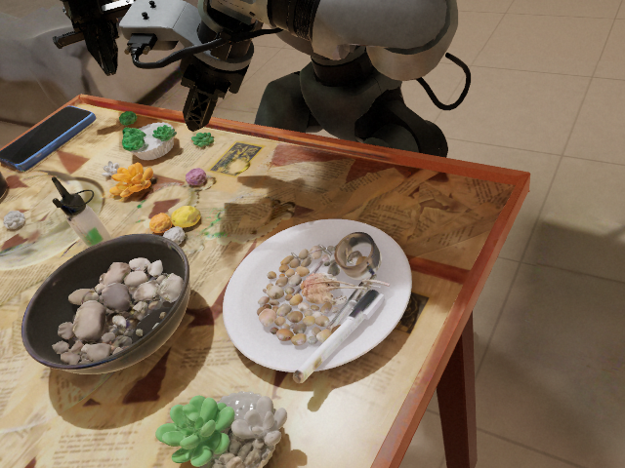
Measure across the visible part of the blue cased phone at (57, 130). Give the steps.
Real size ≈ 14.0 cm
Edges: (6, 165), (87, 110)
Size in the image = √((87 - 6)² + (165 - 110)²) = 98 px
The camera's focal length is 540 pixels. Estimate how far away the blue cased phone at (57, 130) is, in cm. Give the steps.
Depth = focal length · real size / size in the image = 540 · 14.0 / 98 = 77.1 cm
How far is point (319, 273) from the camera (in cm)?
52.1
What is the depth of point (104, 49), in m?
0.702
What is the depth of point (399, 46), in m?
0.396
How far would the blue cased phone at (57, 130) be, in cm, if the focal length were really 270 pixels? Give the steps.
Depth = focal length · real size / size in the image = 270 · 14.0 / 98 = 38.6 cm
